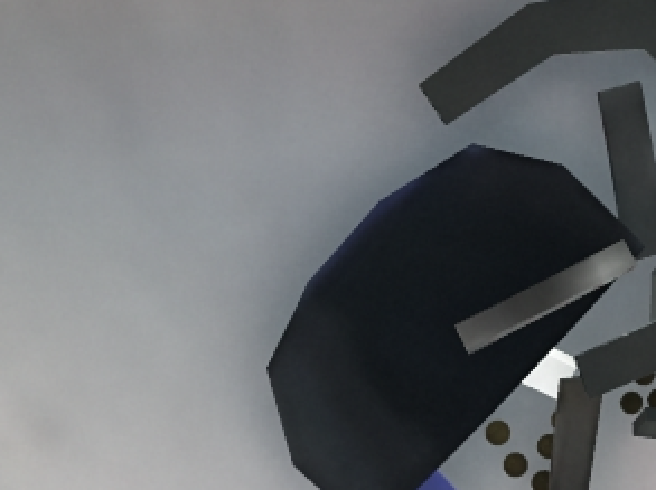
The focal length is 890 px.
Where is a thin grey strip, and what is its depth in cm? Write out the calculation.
Location: (504, 316)
Edge pixels: (461, 340), (630, 253)
Size in pixels = sqrt((630 - 461)^2 + (340 - 253)^2) = 190 px
Real size ≈ 2.3 cm
Distance from the camera = focal length * real size / size in pixels = 890 * 2.3 / 190 = 10.8 cm
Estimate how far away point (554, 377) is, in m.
0.115
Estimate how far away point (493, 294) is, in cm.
10.9
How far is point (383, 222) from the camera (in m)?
0.109
